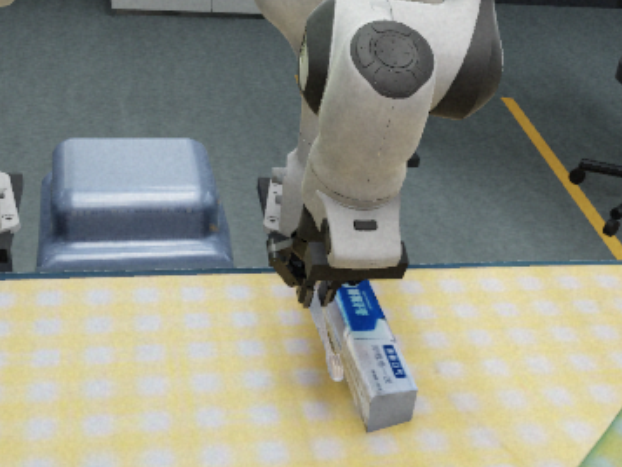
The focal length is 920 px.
What's the 3D distance the surface at (575,382) to the surface at (110,145)? Report lengths in centimetres. Tell me briefly.

Estimated: 75.4 centimetres.

Let me check the distance from the surface at (337,65) to the surface at (128,450). Report lengths in centimetres. Answer in a sentence.

It's about 41.7 centimetres.

Guess how far the surface at (128,450) is from the lens. Report lengths in centimetres. Tell me briefly.

87.9 centimetres.

What distance separates the surface at (337,65) from the camera? Report lengths in centimetres. Tell me briefly.

Estimated at 74.6 centimetres.

Tell me how far it is between the surface at (267,229) and the surface at (600,335). Report lengths in centimetres. Tell me briefly.

Close to 45.1 centimetres.

Work out which of the surface at (267,229) and the surface at (241,337) is closer to the camera. Answer in a sentence.

The surface at (241,337) is the nearer one.

